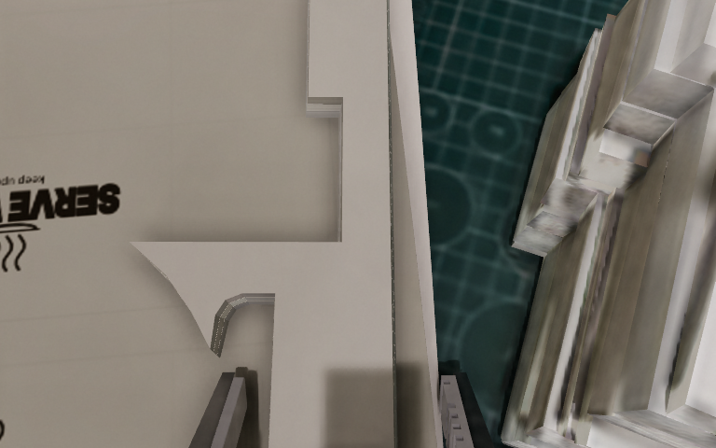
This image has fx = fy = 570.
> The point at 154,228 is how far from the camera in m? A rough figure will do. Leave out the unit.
0.19
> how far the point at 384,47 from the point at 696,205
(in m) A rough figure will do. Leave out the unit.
0.12
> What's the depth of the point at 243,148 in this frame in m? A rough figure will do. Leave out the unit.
0.20
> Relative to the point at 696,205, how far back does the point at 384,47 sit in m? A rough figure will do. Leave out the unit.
0.09
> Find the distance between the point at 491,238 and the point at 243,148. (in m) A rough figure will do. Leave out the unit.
0.09
